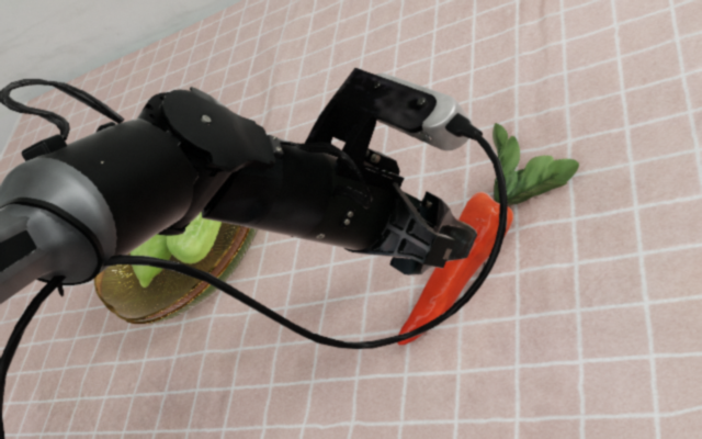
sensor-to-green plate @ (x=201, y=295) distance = 69.5 cm
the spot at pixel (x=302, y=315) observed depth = 65.6 cm
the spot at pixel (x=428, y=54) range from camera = 74.1 cm
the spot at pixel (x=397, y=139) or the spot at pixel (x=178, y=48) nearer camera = The spot at pixel (x=397, y=139)
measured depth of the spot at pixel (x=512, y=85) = 64.9 cm
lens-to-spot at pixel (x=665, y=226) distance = 50.0 cm
